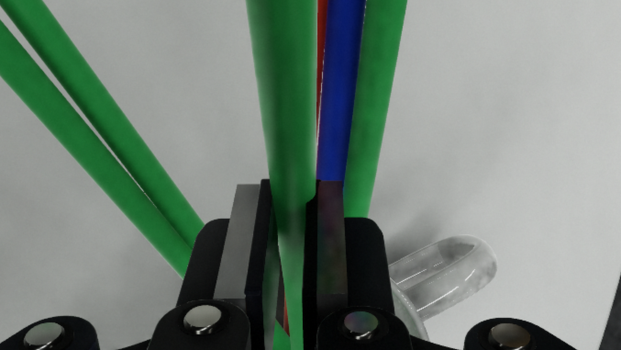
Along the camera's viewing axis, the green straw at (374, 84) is 17 cm out.
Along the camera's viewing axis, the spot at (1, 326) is 35 cm out.
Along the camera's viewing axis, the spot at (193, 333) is 9 cm out.
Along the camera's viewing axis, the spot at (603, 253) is 34 cm out.
